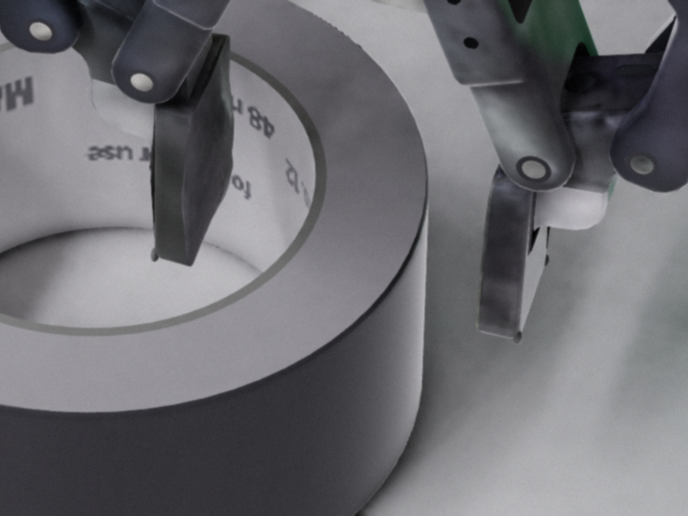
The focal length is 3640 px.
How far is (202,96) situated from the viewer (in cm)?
61.9

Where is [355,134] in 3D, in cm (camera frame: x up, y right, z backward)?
(2.2, 0.2, -65.5)

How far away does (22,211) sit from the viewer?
700mm

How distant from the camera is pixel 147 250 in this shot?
70.6 cm

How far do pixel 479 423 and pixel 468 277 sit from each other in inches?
1.51

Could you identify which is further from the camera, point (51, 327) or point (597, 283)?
point (597, 283)

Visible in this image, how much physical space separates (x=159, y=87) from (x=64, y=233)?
0.105 metres

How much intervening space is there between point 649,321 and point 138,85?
0.432 feet

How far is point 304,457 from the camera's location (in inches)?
24.87

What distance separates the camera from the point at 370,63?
0.669 meters

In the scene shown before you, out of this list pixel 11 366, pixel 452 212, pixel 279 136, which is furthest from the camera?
pixel 452 212

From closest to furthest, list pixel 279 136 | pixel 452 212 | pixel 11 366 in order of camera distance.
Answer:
pixel 11 366 → pixel 279 136 → pixel 452 212

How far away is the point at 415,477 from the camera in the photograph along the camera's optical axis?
664mm

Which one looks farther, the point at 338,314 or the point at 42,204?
the point at 42,204

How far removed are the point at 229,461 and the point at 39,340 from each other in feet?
0.126

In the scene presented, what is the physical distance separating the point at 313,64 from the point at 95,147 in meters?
0.051

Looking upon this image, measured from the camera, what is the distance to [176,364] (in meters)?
0.614

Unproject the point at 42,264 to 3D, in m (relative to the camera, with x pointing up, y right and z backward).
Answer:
(-0.001, -0.058, -0.702)

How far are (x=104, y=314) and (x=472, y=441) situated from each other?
7.6 cm

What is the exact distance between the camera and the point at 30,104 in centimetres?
68.2

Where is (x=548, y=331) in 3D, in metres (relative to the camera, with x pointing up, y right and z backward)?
(-0.014, 0.039, -0.691)

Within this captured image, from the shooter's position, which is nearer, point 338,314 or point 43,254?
point 338,314

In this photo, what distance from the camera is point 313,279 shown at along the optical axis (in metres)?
0.629
